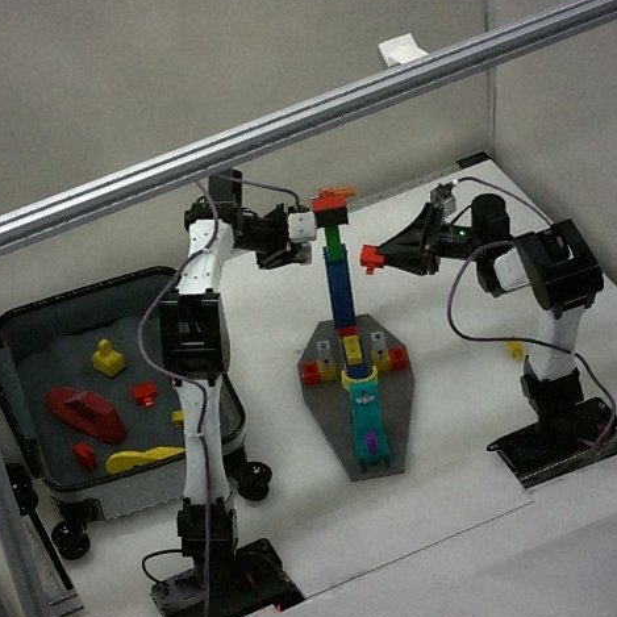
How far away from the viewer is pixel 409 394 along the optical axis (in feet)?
10.095

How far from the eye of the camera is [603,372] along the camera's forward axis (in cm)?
308.1

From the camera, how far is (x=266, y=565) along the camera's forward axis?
2.793 meters

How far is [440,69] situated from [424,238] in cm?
93.5

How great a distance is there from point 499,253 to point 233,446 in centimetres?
53.5

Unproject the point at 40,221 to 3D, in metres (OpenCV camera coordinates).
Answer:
(-0.286, -0.092, 1.907)

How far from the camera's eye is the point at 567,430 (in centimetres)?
290.7

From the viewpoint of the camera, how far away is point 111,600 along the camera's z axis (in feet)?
9.236

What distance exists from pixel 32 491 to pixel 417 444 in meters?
0.649

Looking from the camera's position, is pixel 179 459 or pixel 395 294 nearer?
pixel 179 459

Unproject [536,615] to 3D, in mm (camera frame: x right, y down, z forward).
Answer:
(340, 458, 2680)

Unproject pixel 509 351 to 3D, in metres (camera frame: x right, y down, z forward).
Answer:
(0.352, 0.076, 3.140)

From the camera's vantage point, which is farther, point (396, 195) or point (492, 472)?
point (396, 195)

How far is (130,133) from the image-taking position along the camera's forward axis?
3.266m

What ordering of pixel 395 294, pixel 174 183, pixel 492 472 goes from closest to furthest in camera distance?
pixel 174 183 → pixel 492 472 → pixel 395 294

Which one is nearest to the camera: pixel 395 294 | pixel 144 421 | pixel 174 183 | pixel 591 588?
pixel 174 183

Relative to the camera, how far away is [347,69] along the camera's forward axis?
133.43 inches

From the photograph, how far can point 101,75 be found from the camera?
3171 millimetres

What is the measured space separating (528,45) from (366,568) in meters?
1.014

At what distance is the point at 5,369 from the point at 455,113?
107.7 centimetres

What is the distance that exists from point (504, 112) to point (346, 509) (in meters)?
1.001

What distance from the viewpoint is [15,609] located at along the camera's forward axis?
278.8 centimetres
